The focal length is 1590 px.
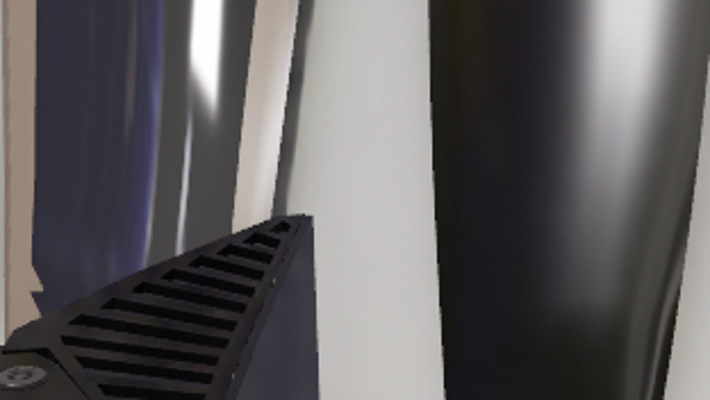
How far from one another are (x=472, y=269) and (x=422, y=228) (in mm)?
12

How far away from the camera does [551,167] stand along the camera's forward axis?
258mm

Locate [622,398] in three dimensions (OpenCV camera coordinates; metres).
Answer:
(0.043, 0.032, 0.251)

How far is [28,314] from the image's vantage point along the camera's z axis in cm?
26.2

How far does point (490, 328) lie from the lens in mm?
258

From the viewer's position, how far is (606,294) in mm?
253

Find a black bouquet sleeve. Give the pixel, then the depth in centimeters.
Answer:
[592, 207], 25.5 centimeters

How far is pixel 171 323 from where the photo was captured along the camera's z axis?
16.8 centimetres

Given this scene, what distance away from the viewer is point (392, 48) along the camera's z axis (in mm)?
274

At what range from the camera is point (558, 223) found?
0.840 feet

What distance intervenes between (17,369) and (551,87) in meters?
0.125

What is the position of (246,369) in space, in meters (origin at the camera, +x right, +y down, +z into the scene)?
(-0.010, 0.016, 0.157)

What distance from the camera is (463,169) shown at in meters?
0.264
